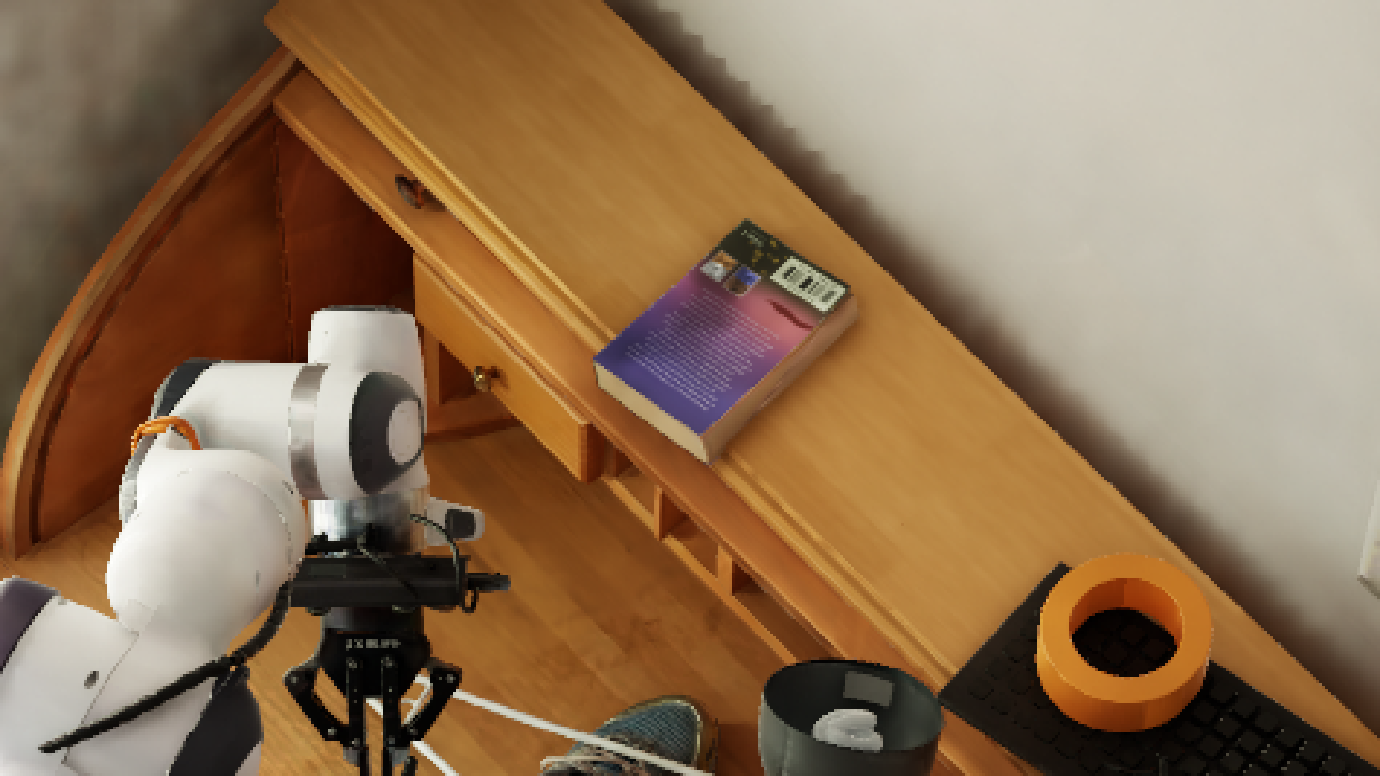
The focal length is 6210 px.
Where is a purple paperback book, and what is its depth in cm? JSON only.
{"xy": [800, 309], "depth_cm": 446.2}
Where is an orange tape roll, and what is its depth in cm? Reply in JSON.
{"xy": [1085, 690], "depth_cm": 424.1}
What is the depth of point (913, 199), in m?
4.495
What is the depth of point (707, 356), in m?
4.445
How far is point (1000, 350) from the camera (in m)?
4.522
